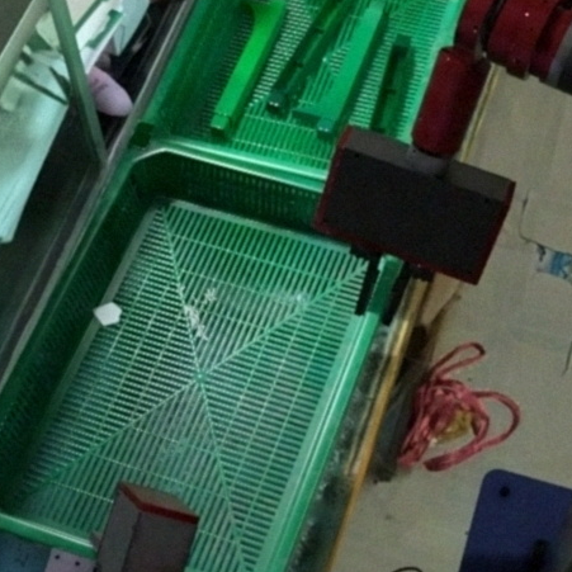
1. From the camera's point of view, which is nearer: the green tray at (322, 435) or the bright green bar at (244, 84)?
green tray
2. From the camera's point of view, which is nearer: point (332, 122) or point (506, 180)?
point (506, 180)
3. From the camera's point of view, which is nearer: point (305, 168) or point (469, 268)?
point (469, 268)
4. Point (38, 424) is how far from the camera in metres?
1.029
5. Estimate the distance that separates point (316, 454) and the green tray at (322, 435). Report lengths in metres.
0.018
6. How much distance separates the camera from point (222, 362) in metres?
1.055
7. distance from camera to point (316, 454) in metres?
0.942
